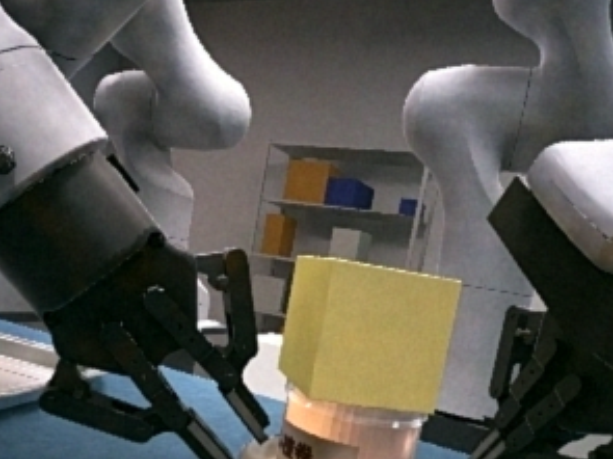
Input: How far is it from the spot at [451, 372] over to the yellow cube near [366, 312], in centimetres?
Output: 38.0
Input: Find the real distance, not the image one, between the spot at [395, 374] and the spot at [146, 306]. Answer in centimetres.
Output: 12.9
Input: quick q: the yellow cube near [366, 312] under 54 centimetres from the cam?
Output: yes
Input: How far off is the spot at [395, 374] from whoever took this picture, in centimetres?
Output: 27.7
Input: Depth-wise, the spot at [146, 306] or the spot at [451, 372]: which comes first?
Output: spot at [146, 306]
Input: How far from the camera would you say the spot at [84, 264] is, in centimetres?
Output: 23.8
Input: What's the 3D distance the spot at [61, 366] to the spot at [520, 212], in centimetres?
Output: 23.2
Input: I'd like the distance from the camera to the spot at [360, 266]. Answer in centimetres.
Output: 27.3
